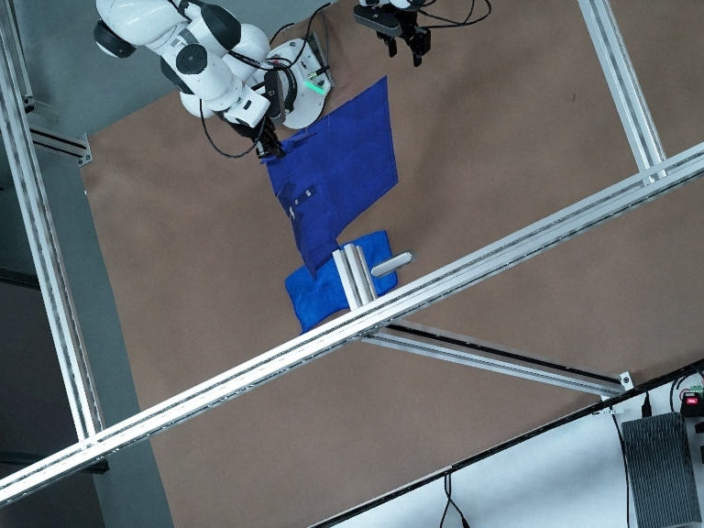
1. what depth is the point at (152, 460) at
[A] 9.07 m [B] 13.92 m [C] 5.91 m
C
2. Where along the depth axis is the point at (635, 422), counting from the camera?
[A] 1.52 m [B] 4.31 m [C] 2.56 m
B
3. Say how far the point at (152, 460) is from the point at (71, 307).
[A] 2.22 m [B] 3.15 m
A
4. Could you estimate how far the point at (115, 242) is from the camera?
[A] 5.16 m [B] 2.53 m
A
